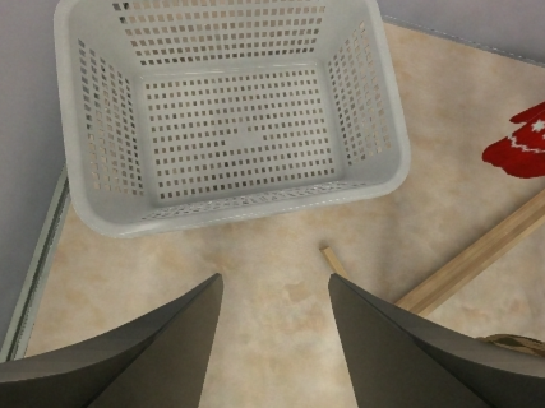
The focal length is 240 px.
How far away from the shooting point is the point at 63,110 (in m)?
0.232

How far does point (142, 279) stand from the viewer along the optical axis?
32.6 centimetres

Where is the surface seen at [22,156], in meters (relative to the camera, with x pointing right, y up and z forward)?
(-0.330, 0.063, 0.320)

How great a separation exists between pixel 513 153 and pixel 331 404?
1.288 feet

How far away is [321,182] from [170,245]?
23.2 centimetres

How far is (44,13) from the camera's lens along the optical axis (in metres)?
0.306

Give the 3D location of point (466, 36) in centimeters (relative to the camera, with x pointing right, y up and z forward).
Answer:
(34.4, 29.7, 43.7)

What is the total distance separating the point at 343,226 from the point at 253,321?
18.9 cm

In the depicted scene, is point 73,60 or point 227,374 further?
point 227,374

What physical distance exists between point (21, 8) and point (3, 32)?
0.128 ft

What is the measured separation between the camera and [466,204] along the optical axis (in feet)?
1.309

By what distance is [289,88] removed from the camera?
1.239 ft

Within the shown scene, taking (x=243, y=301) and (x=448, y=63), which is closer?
(x=243, y=301)

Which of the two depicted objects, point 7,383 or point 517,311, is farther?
point 517,311

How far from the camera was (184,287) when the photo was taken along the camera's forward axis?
33.1 centimetres

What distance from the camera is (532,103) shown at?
43.7 centimetres

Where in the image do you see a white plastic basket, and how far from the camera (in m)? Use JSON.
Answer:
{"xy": [340, 24], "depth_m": 0.328}

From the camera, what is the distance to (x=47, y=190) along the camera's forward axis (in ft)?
1.224
